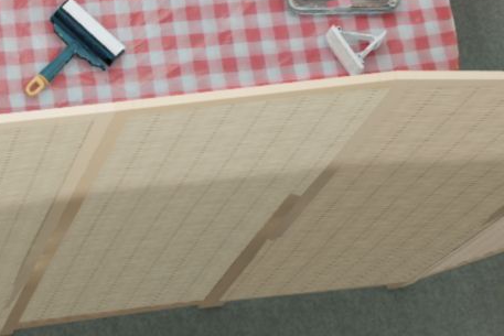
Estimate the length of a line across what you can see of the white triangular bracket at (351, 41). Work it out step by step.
Real span ≈ 9.7 cm
Edge pixels: (331, 27), (368, 53)
Span in the image = √((368 - 331)² + (53 - 27)²) = 45 px
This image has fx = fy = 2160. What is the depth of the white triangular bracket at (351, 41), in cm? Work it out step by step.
Distance = focal length × real span / span in the image = 2160 × 9.7 / 45 = 465.6 cm
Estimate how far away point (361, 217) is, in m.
4.395
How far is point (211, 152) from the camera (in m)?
3.777
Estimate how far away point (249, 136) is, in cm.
371.2
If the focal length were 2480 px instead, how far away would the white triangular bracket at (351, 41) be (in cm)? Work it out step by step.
Distance = focal length × real span / span in the image = 2480 × 9.7 / 45 = 534.6 cm
